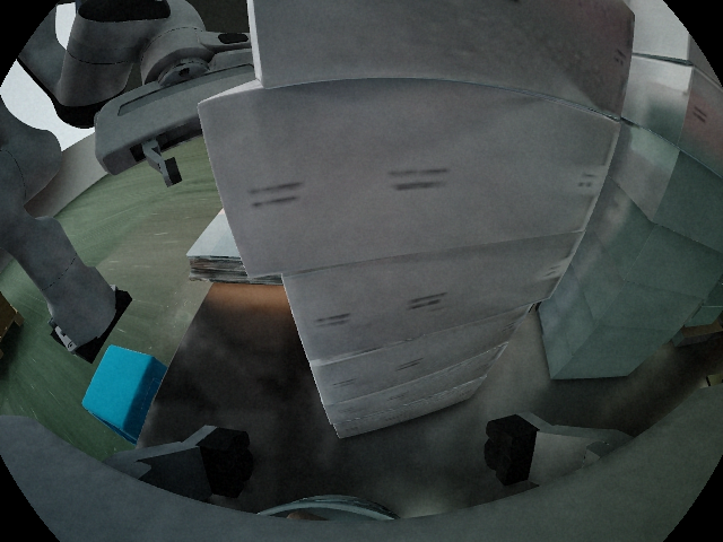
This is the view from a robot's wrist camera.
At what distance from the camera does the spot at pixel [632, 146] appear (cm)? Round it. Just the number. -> 15
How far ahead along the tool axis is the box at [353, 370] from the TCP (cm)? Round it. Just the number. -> 9
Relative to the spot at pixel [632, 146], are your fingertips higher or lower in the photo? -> lower
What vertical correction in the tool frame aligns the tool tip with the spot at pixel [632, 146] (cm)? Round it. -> 18 up
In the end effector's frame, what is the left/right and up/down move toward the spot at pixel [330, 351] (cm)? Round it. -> 2 to the left / 2 up
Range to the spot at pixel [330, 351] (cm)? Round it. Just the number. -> 15
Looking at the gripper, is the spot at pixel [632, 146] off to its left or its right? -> right
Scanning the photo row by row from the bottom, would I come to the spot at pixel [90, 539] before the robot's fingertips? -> yes
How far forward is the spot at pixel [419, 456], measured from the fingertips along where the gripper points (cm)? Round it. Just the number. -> 20
